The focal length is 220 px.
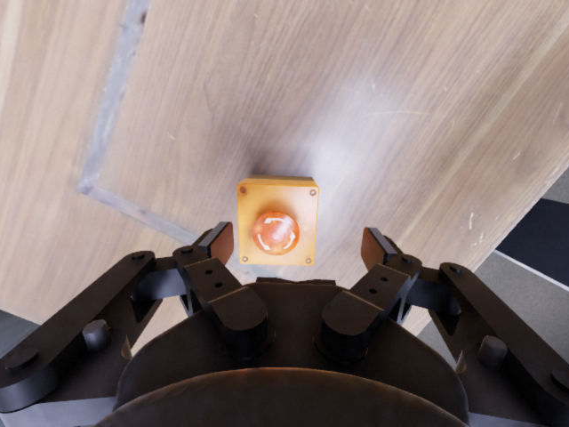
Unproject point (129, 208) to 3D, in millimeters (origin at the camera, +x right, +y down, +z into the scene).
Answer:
(-178, -5, 271)

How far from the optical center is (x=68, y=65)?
9.08 inches

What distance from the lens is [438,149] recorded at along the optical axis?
23.6cm

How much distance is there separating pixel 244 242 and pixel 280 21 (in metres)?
0.209

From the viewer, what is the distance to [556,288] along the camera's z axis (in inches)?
48.69

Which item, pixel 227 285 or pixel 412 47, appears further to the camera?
pixel 412 47

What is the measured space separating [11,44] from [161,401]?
0.364 metres

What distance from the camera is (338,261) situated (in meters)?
0.279

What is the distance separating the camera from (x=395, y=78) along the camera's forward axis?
0.219 meters

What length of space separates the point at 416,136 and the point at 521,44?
124 mm

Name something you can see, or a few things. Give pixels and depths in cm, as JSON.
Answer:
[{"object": "orange box", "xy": [275, 235], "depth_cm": 18.2}]

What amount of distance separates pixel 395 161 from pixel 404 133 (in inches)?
1.17

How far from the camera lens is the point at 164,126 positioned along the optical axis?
243 mm

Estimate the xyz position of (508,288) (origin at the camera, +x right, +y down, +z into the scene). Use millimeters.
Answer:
(1329, 447, 1249)

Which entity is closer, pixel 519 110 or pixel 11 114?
pixel 519 110

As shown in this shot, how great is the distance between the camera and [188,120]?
0.240 meters

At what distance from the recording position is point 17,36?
8.90 inches
